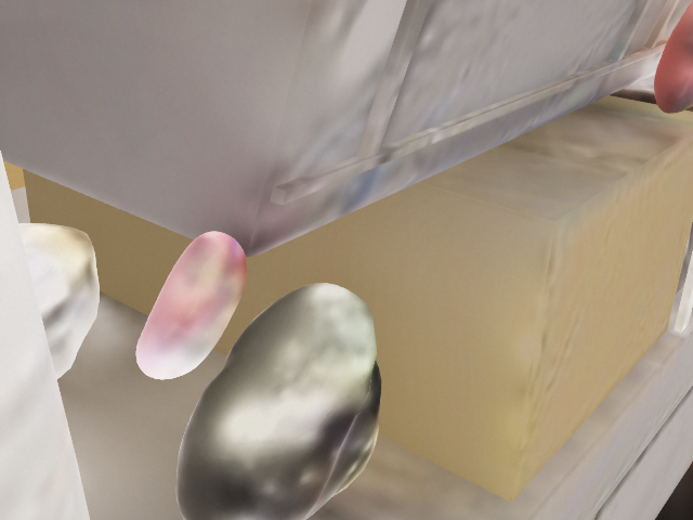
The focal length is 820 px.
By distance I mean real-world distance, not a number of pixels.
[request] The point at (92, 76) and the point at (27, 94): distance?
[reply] 4 cm
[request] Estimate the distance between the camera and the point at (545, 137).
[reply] 36 cm
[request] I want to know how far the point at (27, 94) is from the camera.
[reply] 27 cm
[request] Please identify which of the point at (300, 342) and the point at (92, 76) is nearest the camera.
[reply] The point at (92, 76)
